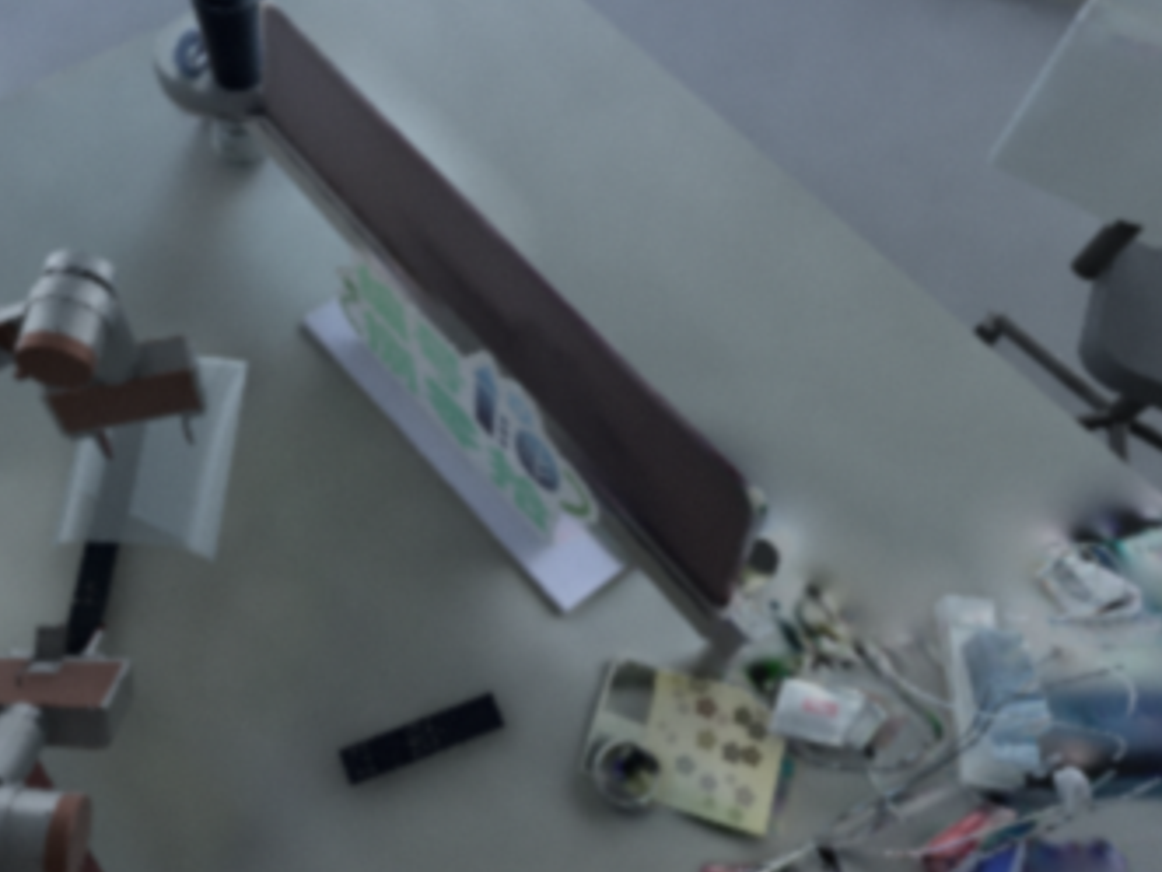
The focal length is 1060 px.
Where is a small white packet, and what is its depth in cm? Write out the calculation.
Position in the image: (810, 723)
Edge pixels: (777, 707), (881, 723)
Size in the image = sqrt((881 - 777)^2 + (723 - 707)^2) = 105 px
Real size ≈ 11.1 cm
Distance = focal length * real size / size in the image = 1060 * 11.1 / 105 = 112.1 cm
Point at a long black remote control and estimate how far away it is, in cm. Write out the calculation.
Position in the image: (365, 765)
Edge pixels: (343, 769), (500, 709)
Size in the image = sqrt((500 - 343)^2 + (769 - 709)^2) = 168 px
Real size ≈ 17.0 cm
Distance = focal length * real size / size in the image = 1060 * 17.0 / 168 = 107.3 cm
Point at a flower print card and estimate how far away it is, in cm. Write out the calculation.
Position in the image: (691, 716)
Edge pixels: (647, 739), (780, 767)
Size in the image = sqrt((780 - 647)^2 + (767 - 739)^2) = 136 px
Real size ≈ 13.8 cm
Distance = focal length * real size / size in the image = 1060 * 13.8 / 136 = 107.6 cm
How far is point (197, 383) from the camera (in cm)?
109.0
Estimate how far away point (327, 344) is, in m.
1.32
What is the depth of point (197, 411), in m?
1.14
